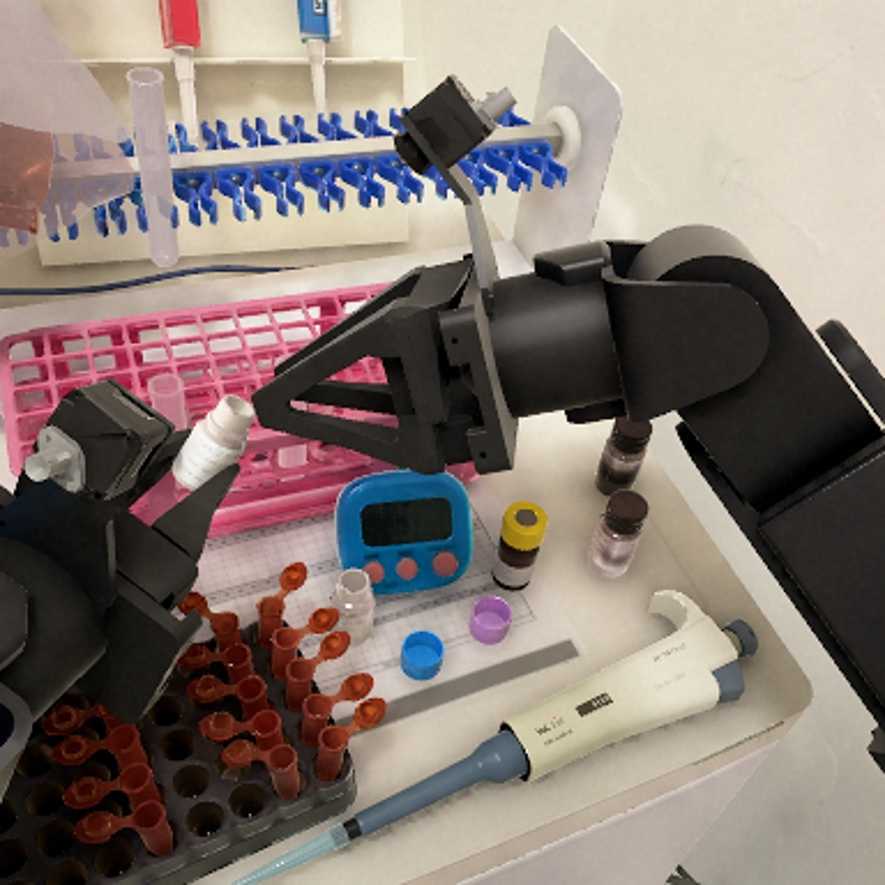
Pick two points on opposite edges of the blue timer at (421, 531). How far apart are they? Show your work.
Real size ≈ 7.1 cm
Edge pixels: (337, 531), (471, 531)
Size in pixels = 471 - 337 = 134 px
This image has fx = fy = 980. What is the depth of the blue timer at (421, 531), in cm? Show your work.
Depth = focal length × real size / size in pixels = 980 × 7.1 / 134 = 51.9 cm
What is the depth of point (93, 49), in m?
0.622
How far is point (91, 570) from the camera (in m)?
0.319
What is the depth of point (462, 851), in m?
0.432
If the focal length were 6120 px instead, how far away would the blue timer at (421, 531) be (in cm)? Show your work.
Depth = focal length × real size / size in pixels = 6120 × 7.1 / 134 = 324.3 cm
